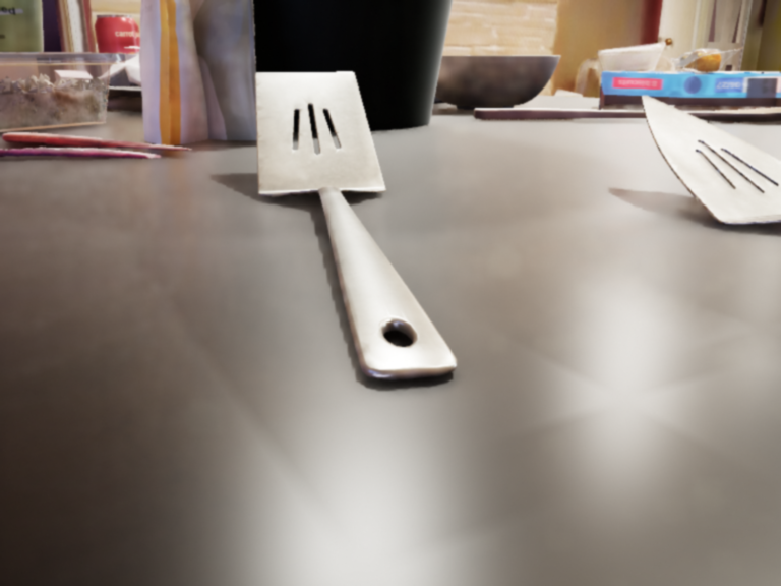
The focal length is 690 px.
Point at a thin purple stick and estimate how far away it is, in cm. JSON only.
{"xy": [69, 151], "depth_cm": 42.5}
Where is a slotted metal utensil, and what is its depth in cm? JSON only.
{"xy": [680, 138], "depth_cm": 29.1}
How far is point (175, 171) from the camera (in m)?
0.375
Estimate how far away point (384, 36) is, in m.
0.532
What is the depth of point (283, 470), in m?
0.103
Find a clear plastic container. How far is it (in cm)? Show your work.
Pixel: (55, 106)
Edge pixels: (61, 61), (63, 127)
Size in the image = √((63 - 61)² + (127 - 61)²) = 66 px
True size ≈ 5.8 cm
Depth = focal length × true size / size in the image = 690 × 5.8 / 66 = 60.6 cm
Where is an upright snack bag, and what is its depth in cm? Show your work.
Pixel: (183, 90)
Edge pixels: (140, 73), (200, 70)
Size in the image = √((200 - 140)² + (73 - 70)²) = 60 px
True size ≈ 4.1 cm
Depth = focal length × true size / size in the image = 690 × 4.1 / 60 = 47.1 cm
